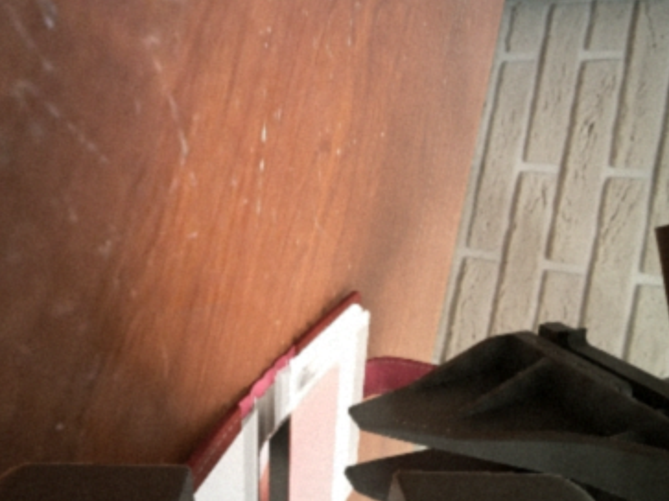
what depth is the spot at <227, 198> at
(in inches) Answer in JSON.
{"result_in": 4.4}
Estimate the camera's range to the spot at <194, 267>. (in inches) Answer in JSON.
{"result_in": 4.1}
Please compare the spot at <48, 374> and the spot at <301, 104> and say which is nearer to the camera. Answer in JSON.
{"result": "spot at <48, 374>"}
